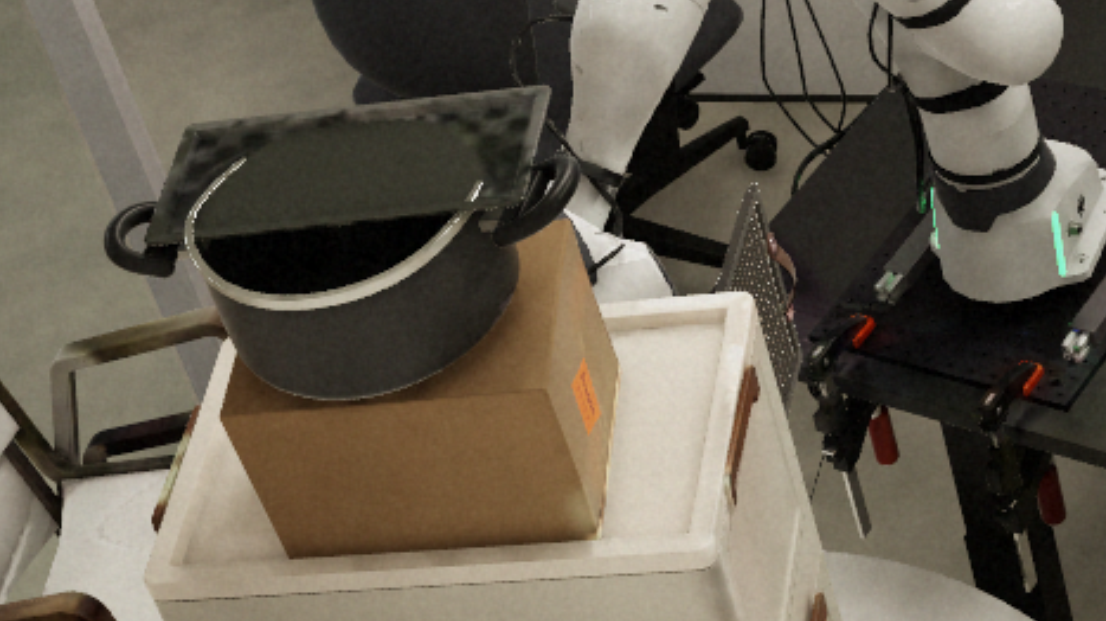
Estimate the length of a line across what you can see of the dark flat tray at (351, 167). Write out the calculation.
Physical size ≈ 30.3 cm
Opposite edges: (163, 186), (539, 144)
Apparent size = sqrt((539 - 163)^2 + (186 - 144)^2) = 378 px
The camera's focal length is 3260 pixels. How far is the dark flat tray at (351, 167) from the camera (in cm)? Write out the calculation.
Distance = focal length * physical size / apparent size = 3260 * 30.3 / 378 = 261.3 cm
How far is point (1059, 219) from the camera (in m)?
3.348
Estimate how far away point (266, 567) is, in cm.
256.8
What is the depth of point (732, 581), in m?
2.500
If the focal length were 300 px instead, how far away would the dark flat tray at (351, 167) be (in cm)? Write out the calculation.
Distance = focal length * physical size / apparent size = 300 * 30.3 / 378 = 24.0 cm
